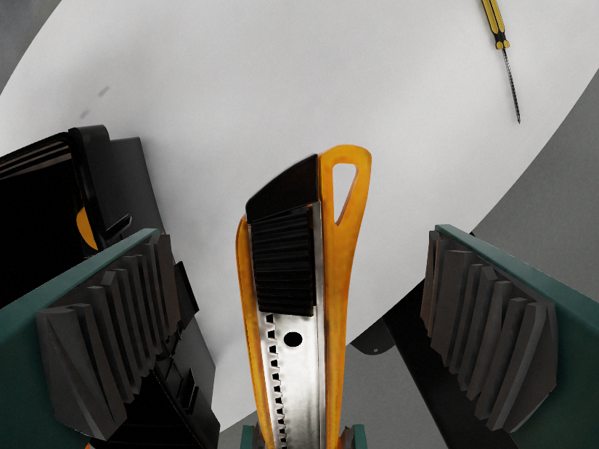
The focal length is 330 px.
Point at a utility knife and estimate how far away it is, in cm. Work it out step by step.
Location: (287, 352)
Endpoints: (241, 303), (347, 313)
Span in the image = sqrt((347 - 241)**2 + (313 - 303)**2) = 106 px
Physical span ~ 3.0 cm
Depth = focal length * physical span / span in the image = 330 * 3.0 / 106 = 9.3 cm
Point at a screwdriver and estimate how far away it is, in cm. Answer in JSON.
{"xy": [493, 19], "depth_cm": 32.2}
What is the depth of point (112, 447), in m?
0.29
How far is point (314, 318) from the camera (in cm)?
9.1
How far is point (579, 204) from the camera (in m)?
1.27
